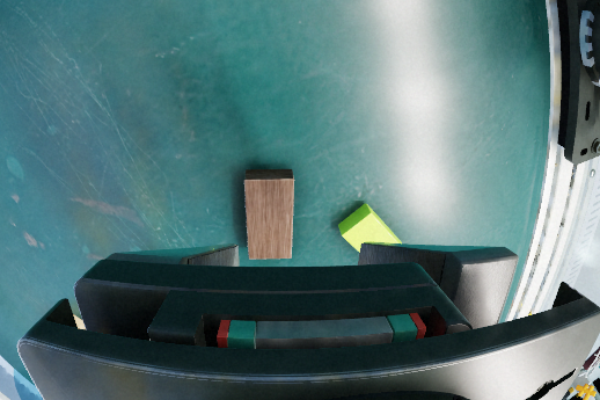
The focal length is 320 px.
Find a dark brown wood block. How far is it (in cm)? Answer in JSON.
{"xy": [264, 228], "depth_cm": 19.1}
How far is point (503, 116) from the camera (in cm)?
17.6
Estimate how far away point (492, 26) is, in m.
0.148
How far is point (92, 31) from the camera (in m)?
0.144
